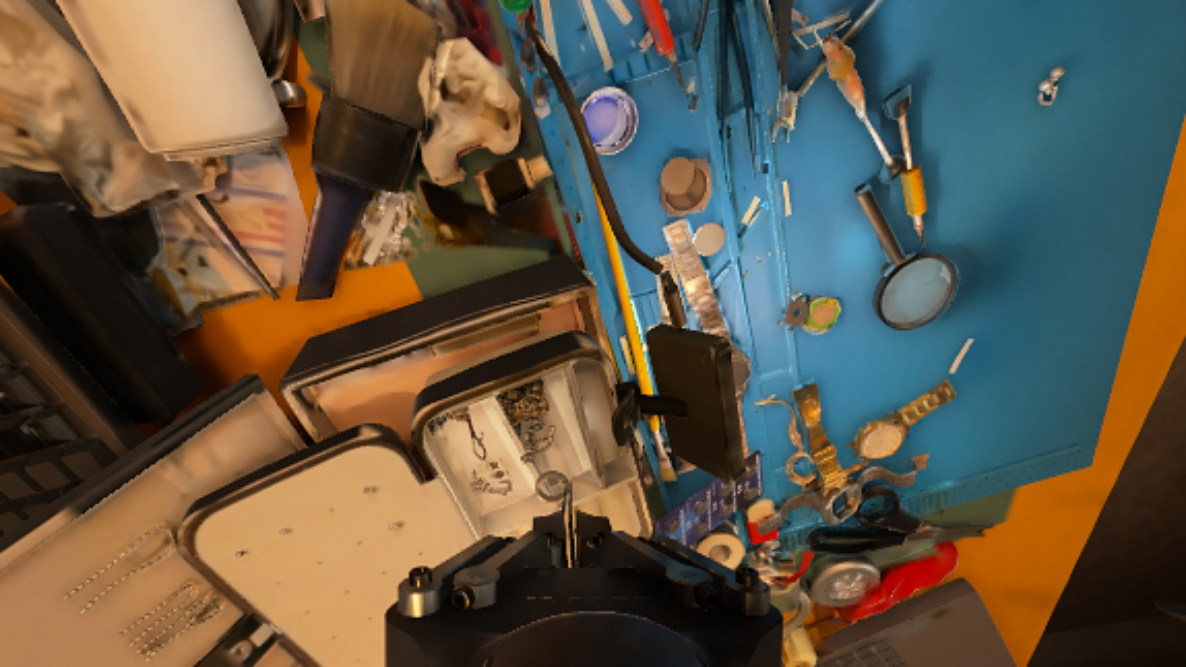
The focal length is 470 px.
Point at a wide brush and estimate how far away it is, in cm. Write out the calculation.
Pixel: (364, 69)
Edges: (314, 132), (419, 141)
Size in pixels = √((419 - 314)² + (141 - 132)²) = 105 px
Actual size ≈ 5.1 cm
Distance = focal length × actual size / size in pixels = 470 × 5.1 / 105 = 22.8 cm
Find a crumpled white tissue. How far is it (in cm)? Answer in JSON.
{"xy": [482, 100], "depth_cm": 23.7}
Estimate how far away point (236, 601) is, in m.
0.238
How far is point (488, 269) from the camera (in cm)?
30.2
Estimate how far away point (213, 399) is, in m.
0.225
